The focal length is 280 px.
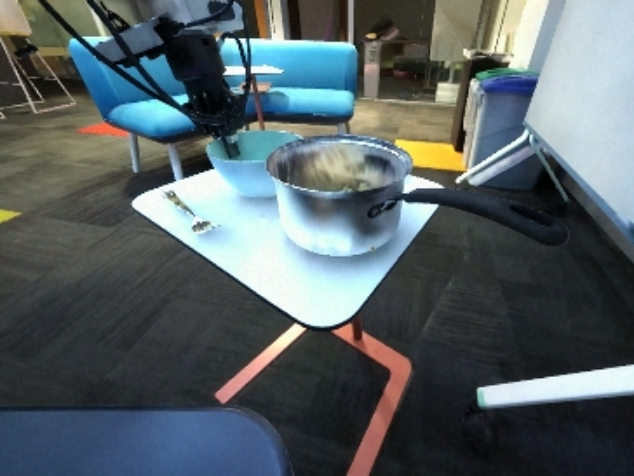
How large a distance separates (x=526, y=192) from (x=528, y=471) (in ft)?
5.204

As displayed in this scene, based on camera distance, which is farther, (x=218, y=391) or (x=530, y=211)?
(x=218, y=391)

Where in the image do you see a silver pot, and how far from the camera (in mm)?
(340, 234), 305 mm

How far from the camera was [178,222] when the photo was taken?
433 millimetres

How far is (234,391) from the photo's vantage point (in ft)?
2.854

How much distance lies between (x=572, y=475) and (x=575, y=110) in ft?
3.642

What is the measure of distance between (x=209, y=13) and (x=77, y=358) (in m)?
1.078

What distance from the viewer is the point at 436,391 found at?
79.0 cm

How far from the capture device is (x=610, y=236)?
1205 mm

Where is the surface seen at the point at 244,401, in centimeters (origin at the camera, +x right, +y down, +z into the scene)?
(-17.3, 43.8, 85.2)

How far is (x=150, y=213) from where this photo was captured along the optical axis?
0.457 metres

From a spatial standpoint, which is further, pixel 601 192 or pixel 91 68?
pixel 91 68

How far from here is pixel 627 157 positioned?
1.909 feet

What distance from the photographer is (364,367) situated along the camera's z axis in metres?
0.876

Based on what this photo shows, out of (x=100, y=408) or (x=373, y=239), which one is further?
(x=373, y=239)

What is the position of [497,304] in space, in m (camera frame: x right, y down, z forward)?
(0.708, 0.248, 0.984)

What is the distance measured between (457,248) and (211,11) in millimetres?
1252

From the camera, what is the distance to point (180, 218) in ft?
1.443
